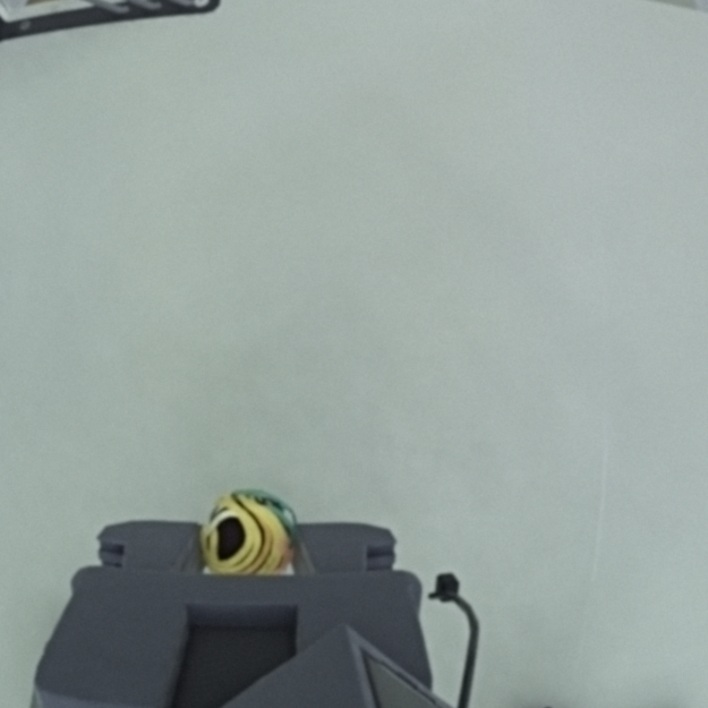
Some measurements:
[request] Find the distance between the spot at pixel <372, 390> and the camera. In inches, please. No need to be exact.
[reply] approximately 10 in
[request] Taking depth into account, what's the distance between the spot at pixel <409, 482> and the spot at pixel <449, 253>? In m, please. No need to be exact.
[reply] approximately 0.11 m
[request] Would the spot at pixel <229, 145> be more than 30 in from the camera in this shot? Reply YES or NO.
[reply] NO
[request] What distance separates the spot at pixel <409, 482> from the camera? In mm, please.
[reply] approximately 261 mm
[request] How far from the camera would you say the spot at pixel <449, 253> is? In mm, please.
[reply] approximately 271 mm
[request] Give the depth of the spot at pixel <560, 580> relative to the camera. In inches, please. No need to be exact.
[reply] approximately 10 in
